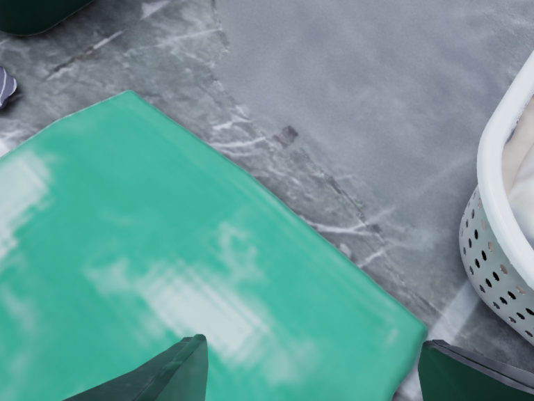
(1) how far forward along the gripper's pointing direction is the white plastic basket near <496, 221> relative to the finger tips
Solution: 0.091 m forward.
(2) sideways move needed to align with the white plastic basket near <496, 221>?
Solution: 0.091 m to the right.
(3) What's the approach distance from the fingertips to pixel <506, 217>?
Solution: That'd be 0.092 m.
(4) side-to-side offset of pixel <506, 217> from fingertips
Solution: Roughly 0.095 m to the right for pixel <506, 217>.
